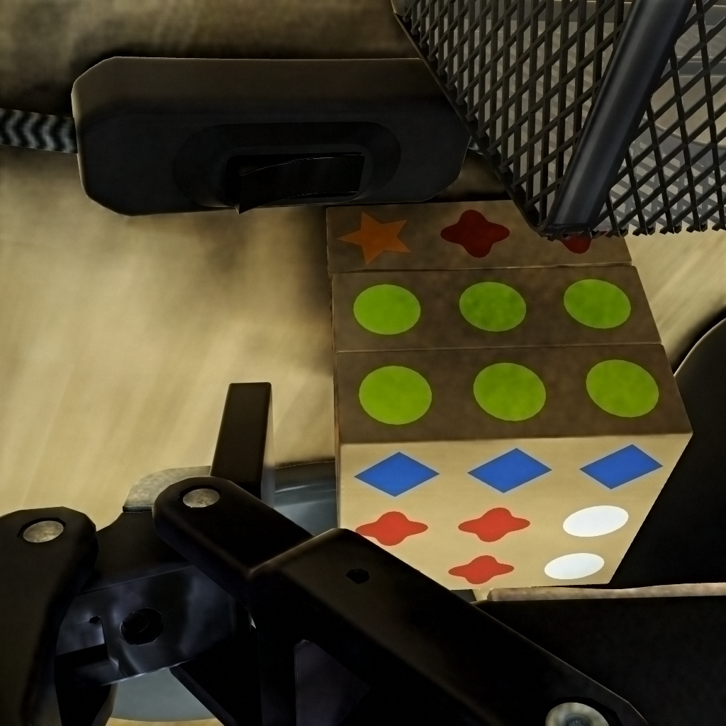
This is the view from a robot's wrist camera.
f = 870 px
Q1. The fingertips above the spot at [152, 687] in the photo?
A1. Yes

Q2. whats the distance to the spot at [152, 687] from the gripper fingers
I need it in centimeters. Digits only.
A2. 18.1

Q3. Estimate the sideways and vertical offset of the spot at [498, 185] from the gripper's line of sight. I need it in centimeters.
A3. 0.3 to the right, 3.6 up

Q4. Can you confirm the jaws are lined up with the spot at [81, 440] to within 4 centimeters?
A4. No

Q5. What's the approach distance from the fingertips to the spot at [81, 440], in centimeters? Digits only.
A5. 2.8

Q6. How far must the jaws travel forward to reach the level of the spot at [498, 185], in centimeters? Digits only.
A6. 2.5

